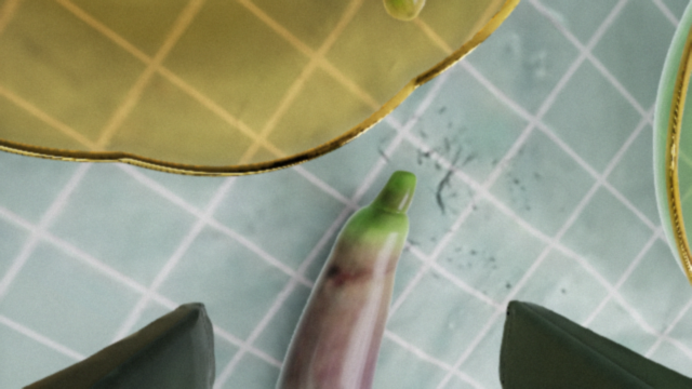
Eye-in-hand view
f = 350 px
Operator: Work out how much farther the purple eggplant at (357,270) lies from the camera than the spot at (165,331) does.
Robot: 61mm
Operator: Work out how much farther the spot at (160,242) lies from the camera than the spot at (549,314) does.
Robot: 73mm
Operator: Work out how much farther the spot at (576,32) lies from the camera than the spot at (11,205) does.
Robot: 23mm
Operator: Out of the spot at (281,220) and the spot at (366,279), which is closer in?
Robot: The spot at (366,279)
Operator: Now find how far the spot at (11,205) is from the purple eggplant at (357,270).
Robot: 134mm
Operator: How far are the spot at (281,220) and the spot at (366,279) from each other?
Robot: 47mm
